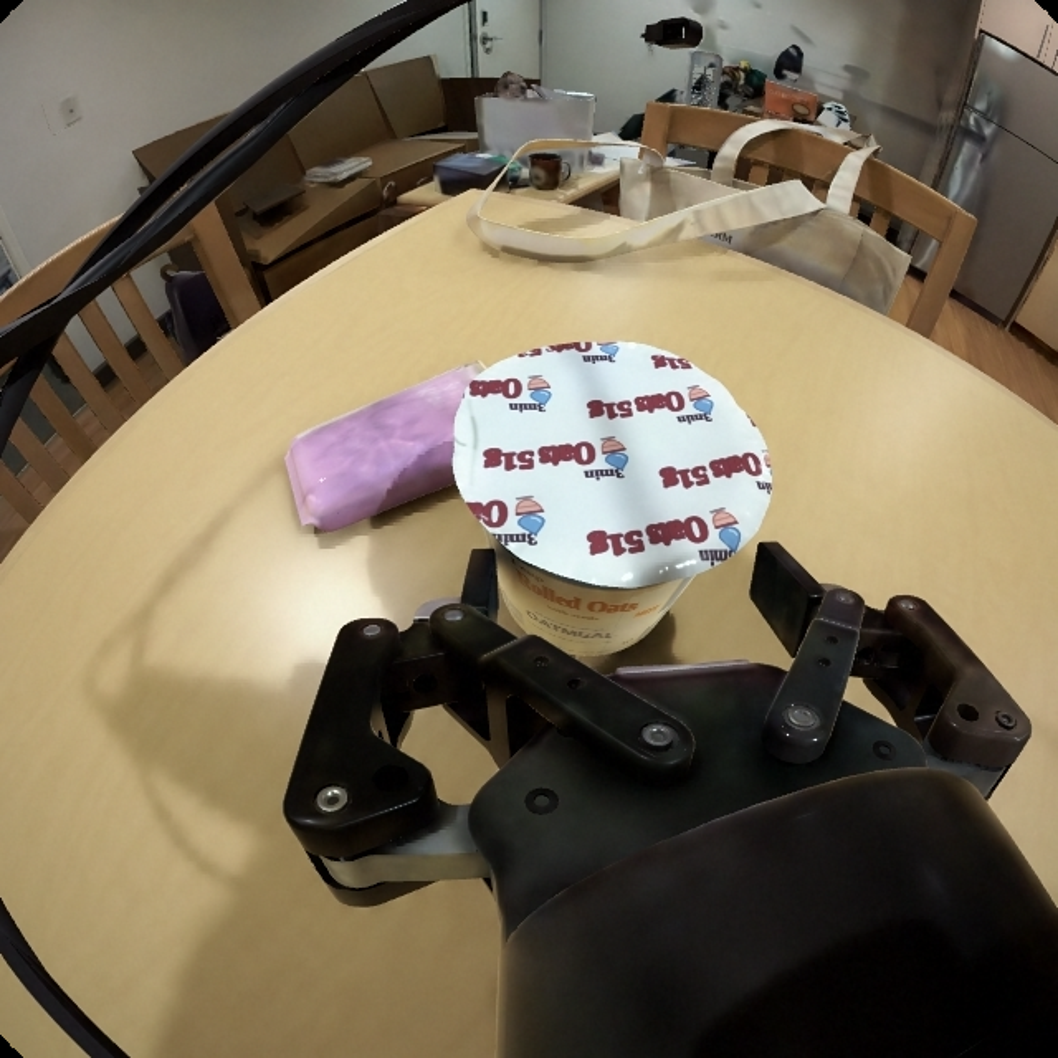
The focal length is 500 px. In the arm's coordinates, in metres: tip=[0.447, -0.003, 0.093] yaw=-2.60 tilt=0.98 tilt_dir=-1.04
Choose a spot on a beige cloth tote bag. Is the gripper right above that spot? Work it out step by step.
Beige cloth tote bag: pixel (784, 233)
Spot straight below the gripper: (610, 600)
Gap right in the image ≈ 0.224 m
Gap up in the image ≈ 0.369 m
Image right, in the arm's axes = (cos(yaw), sin(yaw)) = (cos(-2.60), sin(-2.60)) = (-0.857, -0.516)
Image up, in the arm's axes = (-sin(yaw), cos(yaw)) = (0.516, -0.857)
Move = gap right × image right + gap up × image up = 0.224 × (-0.857, -0.516) + 0.369 × (0.516, -0.857) = (-0.002, -0.432) m
Target = tip + move = (0.447, -0.003) + (-0.002, -0.432) = (0.445, -0.435) m
Distance to move = √((-0.002)² + (-0.432)²) = 0.432 m
Lined up (within 0.02 m)? 0.432 ≥ 0.02, so no
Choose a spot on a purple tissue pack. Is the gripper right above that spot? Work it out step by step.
Purple tissue pack: pixel (351, 447)
Spot straight below the gripper: (610, 600)
Gap right in the image ≈ -0.115 m
Gap up in the image ≈ 0.071 m
Image right, in the arm's axes = (cos(yaw), sin(yaw)) = (cos(-2.60), sin(-2.60)) = (-0.857, -0.516)
Image up, in the arm's axes = (-sin(yaw), cos(yaw)) = (0.516, -0.857)
Move = gap right × image right + gap up × image up = -0.115 × (-0.857, -0.516) + 0.071 × (0.516, -0.857) = (0.135, -0.002) m
Target = tip + move = (0.447, -0.003) + (0.135, -0.002) = (0.582, -0.005) m
Distance to move = √(0.135² + (-0.002)²) = 0.135 m
Lined up (within 0.02 m)? 0.135 ≥ 0.02, so no
